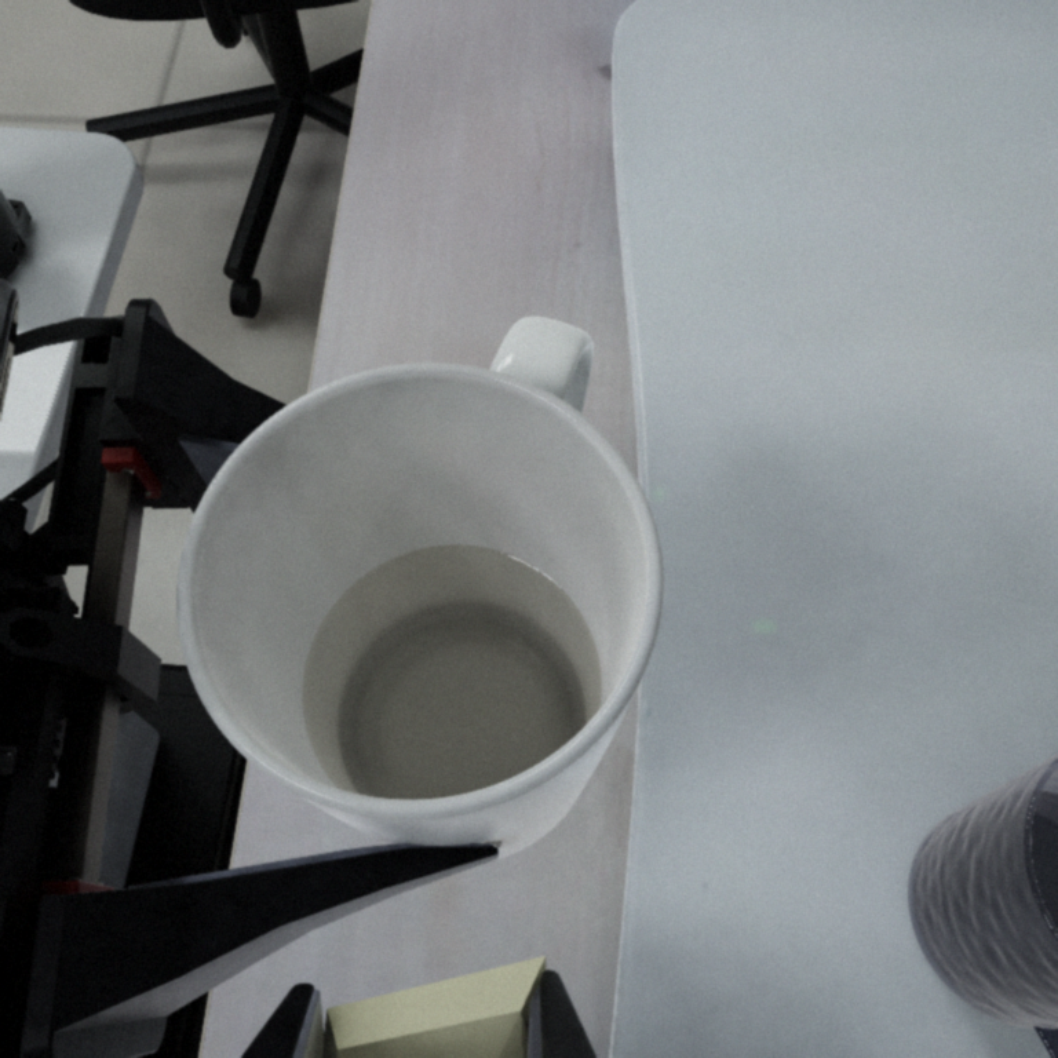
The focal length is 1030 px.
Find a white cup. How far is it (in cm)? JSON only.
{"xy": [350, 612], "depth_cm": 24.9}
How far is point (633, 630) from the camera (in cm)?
18.8
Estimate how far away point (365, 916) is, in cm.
40.8
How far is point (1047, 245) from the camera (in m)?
0.49
